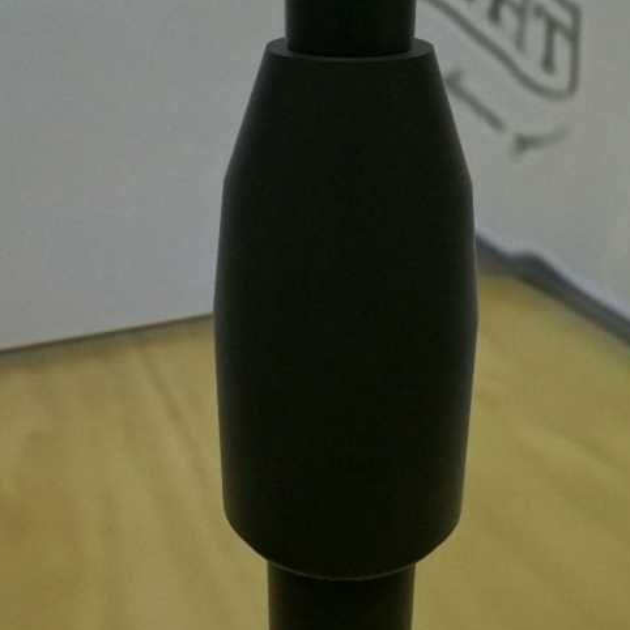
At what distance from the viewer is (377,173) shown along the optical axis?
75mm

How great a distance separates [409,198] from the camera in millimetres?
76

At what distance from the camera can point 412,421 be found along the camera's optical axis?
0.083m

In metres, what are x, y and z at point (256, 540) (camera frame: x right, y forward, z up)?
(-0.005, 0.090, -0.021)

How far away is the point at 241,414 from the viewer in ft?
0.282

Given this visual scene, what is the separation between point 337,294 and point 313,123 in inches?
0.52

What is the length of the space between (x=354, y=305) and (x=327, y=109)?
15 mm

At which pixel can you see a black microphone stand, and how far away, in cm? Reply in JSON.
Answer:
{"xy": [352, 169], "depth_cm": 7.5}

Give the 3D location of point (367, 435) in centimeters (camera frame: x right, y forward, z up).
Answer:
(0.4, 8.2, -1.0)

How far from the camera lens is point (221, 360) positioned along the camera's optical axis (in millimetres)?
87

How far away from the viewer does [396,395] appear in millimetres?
81

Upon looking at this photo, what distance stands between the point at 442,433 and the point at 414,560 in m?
0.013

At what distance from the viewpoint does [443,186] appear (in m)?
0.078

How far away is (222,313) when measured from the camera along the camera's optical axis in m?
0.085
